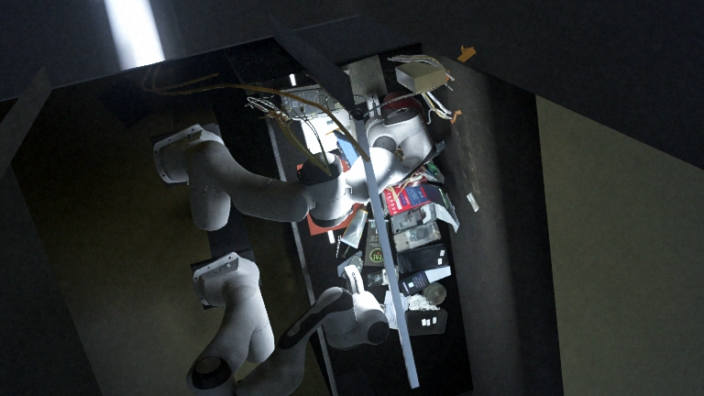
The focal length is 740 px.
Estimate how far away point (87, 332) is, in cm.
330.2
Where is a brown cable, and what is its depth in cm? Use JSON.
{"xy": [335, 118], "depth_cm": 184.6}
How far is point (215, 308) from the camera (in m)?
3.419
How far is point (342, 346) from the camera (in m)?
2.084
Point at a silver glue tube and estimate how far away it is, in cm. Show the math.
Position in the image: (356, 229)
Edge pixels: (348, 244), (366, 208)
Size in the image = √((366 - 348)² + (244 - 208)²) = 40 px
True size ≈ 14.9 cm
Depth = focal length × true size / size in the image = 740 × 14.9 / 40 = 275.6 cm
